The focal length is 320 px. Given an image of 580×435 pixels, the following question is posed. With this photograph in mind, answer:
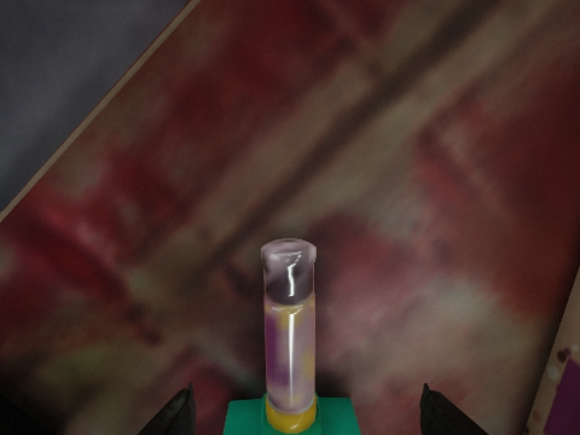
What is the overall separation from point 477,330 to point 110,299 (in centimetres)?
16.6

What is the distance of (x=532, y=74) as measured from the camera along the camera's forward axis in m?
0.13

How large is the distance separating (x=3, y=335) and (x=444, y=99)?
0.21 m

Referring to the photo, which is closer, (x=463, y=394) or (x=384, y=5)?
(x=384, y=5)

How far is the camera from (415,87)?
0.13m

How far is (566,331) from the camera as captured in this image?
14.6 cm

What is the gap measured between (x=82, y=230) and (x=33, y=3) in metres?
0.84

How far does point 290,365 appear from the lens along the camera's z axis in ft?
0.40

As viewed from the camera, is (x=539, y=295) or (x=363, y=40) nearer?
(x=363, y=40)

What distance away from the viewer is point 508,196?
5.38 inches

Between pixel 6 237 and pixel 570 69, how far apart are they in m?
0.24

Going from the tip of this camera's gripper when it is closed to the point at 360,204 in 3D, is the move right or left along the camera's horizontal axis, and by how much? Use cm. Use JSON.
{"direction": "right", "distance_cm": 2.4}

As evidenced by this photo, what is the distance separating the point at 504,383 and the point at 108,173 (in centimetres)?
20.2

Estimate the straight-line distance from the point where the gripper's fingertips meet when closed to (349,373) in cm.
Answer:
5.6

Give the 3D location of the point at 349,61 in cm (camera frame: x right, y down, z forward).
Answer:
(2.3, -6.0, 12.3)

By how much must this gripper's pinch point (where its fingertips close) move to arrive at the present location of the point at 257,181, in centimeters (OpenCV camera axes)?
(-1.9, -7.4, 2.9)

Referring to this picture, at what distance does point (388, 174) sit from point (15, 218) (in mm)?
156

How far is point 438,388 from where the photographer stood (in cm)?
15.5

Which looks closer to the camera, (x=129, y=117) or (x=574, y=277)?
(x=129, y=117)

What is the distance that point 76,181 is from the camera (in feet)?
0.42

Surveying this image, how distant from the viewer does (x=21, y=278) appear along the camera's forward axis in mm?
137

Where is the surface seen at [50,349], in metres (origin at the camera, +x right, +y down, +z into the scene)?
(-0.109, 0.060, 0.144)

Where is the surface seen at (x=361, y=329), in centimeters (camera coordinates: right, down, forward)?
(3.3, 5.1, 14.7)

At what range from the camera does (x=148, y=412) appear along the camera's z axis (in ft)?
0.50

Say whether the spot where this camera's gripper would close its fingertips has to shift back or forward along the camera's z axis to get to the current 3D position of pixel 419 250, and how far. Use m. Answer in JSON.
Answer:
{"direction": "forward", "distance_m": 0.038}
